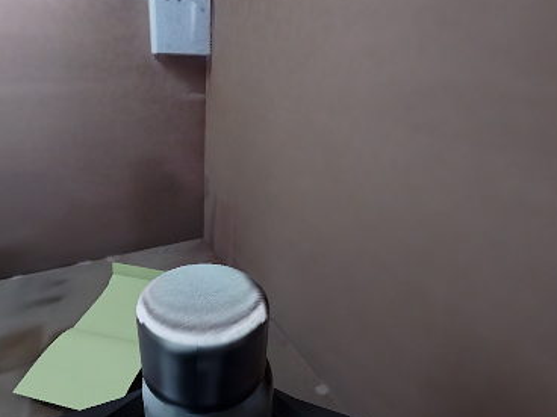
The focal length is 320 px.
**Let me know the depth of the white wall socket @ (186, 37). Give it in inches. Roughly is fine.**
18

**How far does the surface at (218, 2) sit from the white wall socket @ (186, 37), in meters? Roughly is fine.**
0.07

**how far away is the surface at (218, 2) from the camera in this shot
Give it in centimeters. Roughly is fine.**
45

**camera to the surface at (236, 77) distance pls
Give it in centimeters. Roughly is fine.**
44

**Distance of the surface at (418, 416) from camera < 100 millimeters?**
No.

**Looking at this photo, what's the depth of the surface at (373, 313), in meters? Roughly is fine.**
0.31

